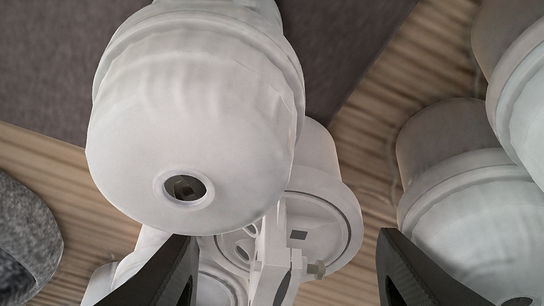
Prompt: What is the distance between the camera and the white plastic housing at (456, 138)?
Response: 14.9 cm

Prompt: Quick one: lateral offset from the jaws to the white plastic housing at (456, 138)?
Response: right: 5.1 cm

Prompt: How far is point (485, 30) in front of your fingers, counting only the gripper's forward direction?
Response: 2.1 cm

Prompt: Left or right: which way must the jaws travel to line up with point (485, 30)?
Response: right

